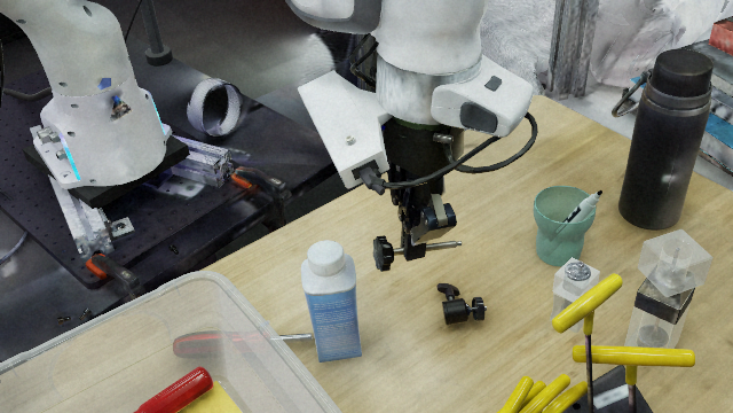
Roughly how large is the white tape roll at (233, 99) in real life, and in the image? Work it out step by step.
Actual size ≈ 9.3 cm
Opposite edges: (202, 132), (227, 82)
Size in pixels = √((227 - 202)² + (132 - 82)²) = 56 px
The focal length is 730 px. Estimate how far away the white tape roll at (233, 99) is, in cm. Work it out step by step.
Distance = focal length · actual size / size in pixels = 730 · 9.3 / 56 = 121.2 cm
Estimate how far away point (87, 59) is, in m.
0.944
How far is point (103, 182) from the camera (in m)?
1.048
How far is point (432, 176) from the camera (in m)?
0.551
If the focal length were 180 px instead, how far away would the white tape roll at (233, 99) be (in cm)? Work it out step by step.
Distance = focal length · actual size / size in pixels = 180 · 9.3 / 56 = 29.9 cm
